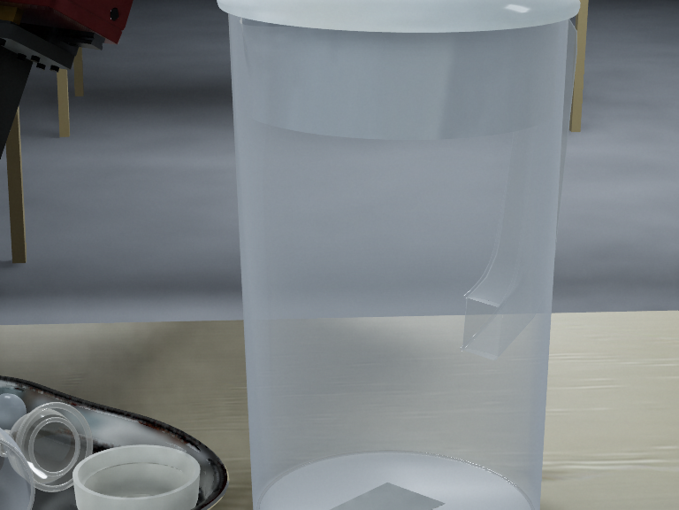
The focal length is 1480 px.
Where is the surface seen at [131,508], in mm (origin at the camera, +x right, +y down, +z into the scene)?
(-81, 98, 574)

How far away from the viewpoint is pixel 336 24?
1.625 feet

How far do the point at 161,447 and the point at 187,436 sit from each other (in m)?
0.02

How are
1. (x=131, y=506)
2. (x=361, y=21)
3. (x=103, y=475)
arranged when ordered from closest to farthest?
(x=361, y=21), (x=131, y=506), (x=103, y=475)

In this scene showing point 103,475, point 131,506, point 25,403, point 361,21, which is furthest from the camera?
point 25,403

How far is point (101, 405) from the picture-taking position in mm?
668

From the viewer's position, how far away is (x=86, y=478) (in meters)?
0.60

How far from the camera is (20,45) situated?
59.3cm

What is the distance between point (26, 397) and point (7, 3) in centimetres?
19.6

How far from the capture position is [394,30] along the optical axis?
0.49m

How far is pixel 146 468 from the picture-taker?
62.1cm

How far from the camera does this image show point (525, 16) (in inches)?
19.90

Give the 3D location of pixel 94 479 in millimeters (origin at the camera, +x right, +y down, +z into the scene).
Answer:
(-101, 92, 610)

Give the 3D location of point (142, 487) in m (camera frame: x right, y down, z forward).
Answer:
(-0.082, 0.097, 0.620)

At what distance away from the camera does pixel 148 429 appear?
65.2 centimetres

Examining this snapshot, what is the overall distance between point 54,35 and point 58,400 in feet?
0.57

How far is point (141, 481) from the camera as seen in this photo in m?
0.62

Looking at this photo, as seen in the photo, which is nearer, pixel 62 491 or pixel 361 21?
pixel 361 21

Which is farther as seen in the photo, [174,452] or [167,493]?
[174,452]

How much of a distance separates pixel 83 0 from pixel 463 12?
0.562 feet

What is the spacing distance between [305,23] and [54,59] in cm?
14.9

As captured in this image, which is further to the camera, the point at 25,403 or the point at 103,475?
the point at 25,403

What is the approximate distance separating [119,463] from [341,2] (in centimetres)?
22.8
